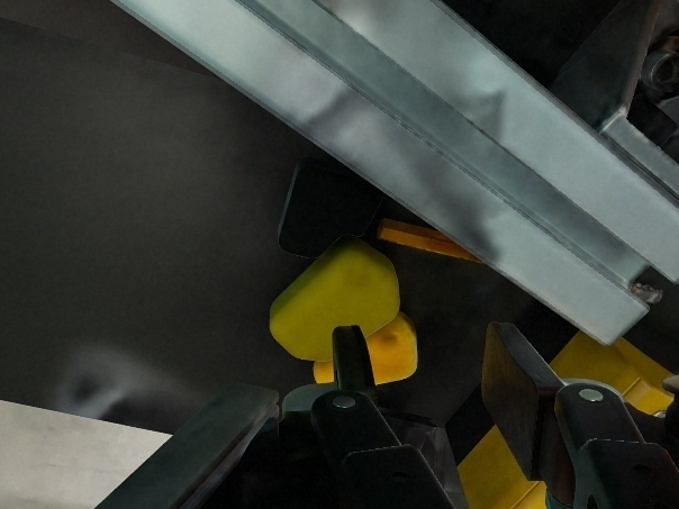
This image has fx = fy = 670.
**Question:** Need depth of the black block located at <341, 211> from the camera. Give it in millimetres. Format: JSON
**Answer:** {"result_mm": 196}

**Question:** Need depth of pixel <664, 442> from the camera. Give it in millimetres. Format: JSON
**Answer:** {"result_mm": 122}

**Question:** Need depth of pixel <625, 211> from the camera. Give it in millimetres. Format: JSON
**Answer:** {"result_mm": 161}

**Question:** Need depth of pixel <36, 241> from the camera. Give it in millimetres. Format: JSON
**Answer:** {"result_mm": 208}

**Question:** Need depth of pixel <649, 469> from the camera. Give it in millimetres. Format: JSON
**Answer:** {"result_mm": 98}

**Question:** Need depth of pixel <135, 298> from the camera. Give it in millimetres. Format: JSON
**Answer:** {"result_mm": 220}

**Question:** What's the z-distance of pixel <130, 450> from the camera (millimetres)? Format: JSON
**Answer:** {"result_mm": 1216}

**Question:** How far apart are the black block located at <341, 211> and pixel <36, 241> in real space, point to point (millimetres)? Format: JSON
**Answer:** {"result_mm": 98}

